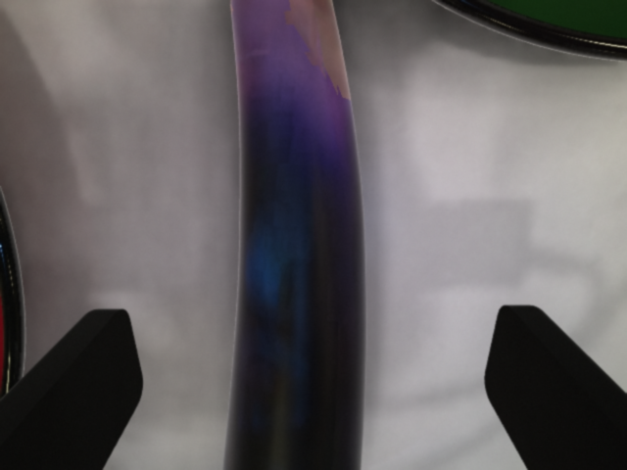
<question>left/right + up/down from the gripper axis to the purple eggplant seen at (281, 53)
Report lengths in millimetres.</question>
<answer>Left 7 millimetres and up 55 millimetres.</answer>
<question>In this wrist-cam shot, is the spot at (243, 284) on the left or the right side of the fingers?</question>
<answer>Left.</answer>
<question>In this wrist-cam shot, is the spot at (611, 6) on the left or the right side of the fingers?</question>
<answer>Right.</answer>
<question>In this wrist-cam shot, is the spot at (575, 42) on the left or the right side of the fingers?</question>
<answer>Right.</answer>
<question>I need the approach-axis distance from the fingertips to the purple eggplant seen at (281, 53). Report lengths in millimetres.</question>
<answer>23 millimetres.</answer>
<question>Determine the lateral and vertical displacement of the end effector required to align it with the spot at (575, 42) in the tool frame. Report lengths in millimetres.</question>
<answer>Right 54 millimetres and up 57 millimetres.</answer>
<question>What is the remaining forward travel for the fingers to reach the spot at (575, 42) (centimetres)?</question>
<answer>2 centimetres.</answer>
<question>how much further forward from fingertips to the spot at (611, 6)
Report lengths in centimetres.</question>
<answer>3 centimetres.</answer>
